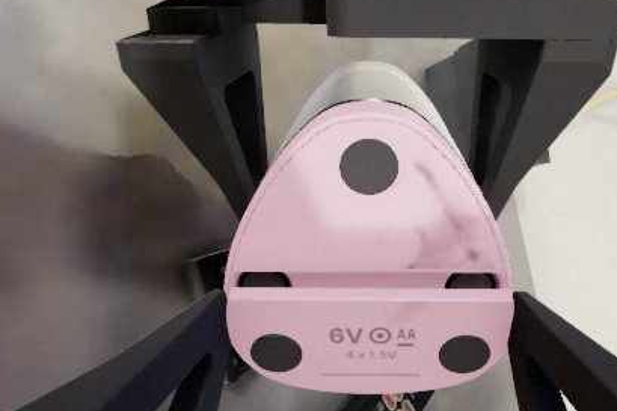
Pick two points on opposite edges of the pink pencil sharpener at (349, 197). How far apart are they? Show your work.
Actual size ≈ 5.4 cm
Edge pixels: (251, 200), (482, 195)
Size in the image = √((482 − 251)² + (200 − 195)²) = 231 px
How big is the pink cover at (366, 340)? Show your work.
Actual size ≈ 7.0 cm
Edge pixels: (230, 340), (506, 342)
Size in the image = √((506 − 230)² + (342 − 340)²) = 276 px
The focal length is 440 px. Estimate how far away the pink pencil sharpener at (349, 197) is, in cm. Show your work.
Depth = focal length × actual size ÷ size in the image = 440 × 5.4 ÷ 231 = 10.3 cm
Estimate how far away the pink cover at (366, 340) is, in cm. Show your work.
Depth = focal length × actual size ÷ size in the image = 440 × 7.0 ÷ 276 = 11.2 cm
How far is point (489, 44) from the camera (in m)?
0.15
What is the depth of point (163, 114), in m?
0.12
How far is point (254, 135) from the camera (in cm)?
16.1
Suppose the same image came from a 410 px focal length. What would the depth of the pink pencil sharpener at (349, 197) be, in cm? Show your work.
Depth = focal length × actual size ÷ size in the image = 410 × 5.4 ÷ 231 = 9.6 cm
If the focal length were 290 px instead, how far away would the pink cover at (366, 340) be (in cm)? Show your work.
Depth = focal length × actual size ÷ size in the image = 290 × 7.0 ÷ 276 = 7.4 cm
